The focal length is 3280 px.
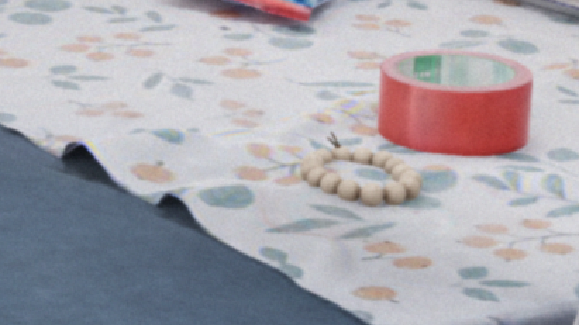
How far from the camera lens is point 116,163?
2.024 meters

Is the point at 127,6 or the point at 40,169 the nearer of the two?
the point at 40,169

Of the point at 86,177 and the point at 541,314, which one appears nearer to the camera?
the point at 541,314

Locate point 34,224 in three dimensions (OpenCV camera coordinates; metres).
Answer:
(-0.150, 0.036, 1.933)

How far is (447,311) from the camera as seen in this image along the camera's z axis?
1.823 meters

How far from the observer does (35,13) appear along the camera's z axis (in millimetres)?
2384

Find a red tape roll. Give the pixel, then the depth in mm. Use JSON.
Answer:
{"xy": [481, 107], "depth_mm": 2101}

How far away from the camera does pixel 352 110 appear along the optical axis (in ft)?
7.155

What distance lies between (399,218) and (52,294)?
0.849 ft

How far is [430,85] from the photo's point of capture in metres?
2.107

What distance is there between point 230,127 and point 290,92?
101 millimetres

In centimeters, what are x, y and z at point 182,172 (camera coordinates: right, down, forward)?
(-6.6, 0.6, 203.3)

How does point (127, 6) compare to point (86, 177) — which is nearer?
point (86, 177)

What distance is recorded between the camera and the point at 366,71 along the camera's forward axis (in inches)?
90.47

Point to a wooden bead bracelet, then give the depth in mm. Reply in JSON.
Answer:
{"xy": [403, 192], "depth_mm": 1999}

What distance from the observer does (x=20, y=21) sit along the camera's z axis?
2362mm

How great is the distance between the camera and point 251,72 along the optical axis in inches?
89.56

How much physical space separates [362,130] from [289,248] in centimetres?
25.3

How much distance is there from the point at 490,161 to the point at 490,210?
97 millimetres
